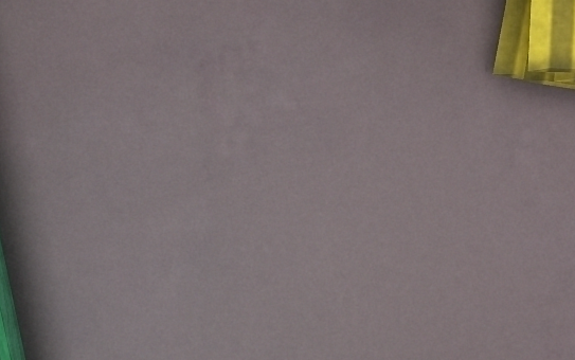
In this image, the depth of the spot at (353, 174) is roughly 0.405 metres.
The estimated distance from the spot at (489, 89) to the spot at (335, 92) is 0.050 metres.
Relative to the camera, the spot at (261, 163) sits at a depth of 0.404 metres.
